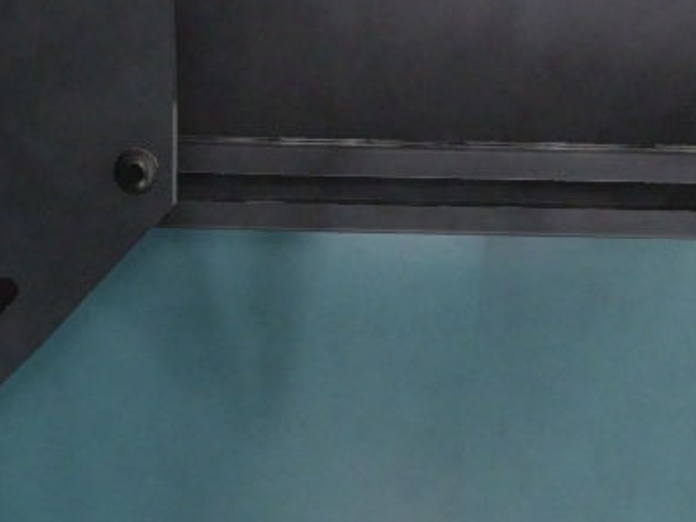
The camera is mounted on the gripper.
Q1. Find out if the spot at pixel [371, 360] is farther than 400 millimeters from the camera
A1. No.

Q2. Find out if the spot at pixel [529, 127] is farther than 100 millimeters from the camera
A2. Yes.

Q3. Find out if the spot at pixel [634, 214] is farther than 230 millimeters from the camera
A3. No.

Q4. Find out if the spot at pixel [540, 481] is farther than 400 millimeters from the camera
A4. No.

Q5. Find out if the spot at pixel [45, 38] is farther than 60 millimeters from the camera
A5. Yes.

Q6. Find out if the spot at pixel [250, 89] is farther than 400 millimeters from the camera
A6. No.

